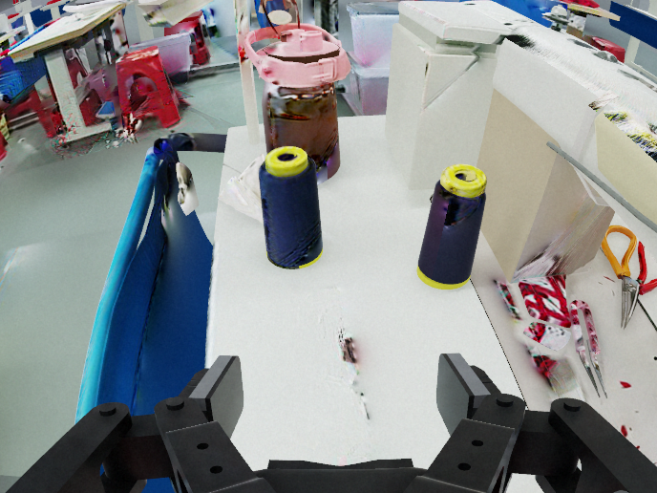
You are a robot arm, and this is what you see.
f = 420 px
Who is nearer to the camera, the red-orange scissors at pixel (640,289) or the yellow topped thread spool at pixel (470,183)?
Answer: the yellow topped thread spool
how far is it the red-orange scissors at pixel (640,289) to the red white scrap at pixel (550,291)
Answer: 11.7 cm
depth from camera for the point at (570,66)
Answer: 26.1 cm
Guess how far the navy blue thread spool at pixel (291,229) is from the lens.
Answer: 36.1 cm
